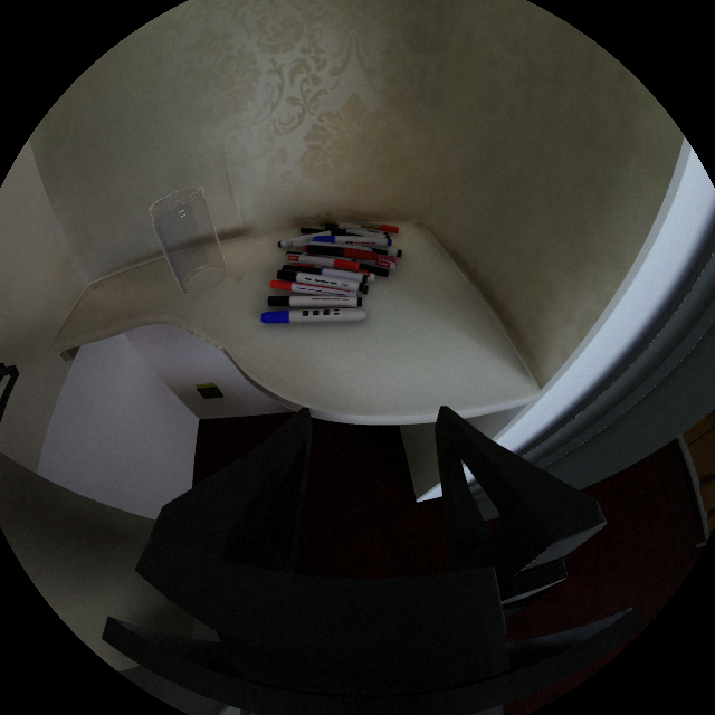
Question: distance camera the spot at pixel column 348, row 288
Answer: 0.385 meters.

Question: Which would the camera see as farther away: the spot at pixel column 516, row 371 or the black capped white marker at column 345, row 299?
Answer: The black capped white marker at column 345, row 299.

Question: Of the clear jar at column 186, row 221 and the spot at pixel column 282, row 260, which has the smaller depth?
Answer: The clear jar at column 186, row 221.

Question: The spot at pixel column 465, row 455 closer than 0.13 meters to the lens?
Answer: Yes.

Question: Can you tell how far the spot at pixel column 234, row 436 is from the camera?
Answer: 1.151 meters.

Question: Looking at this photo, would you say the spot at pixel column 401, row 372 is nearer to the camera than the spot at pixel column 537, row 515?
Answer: No.

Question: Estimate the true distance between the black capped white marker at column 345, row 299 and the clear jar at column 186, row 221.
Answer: 0.274 meters.

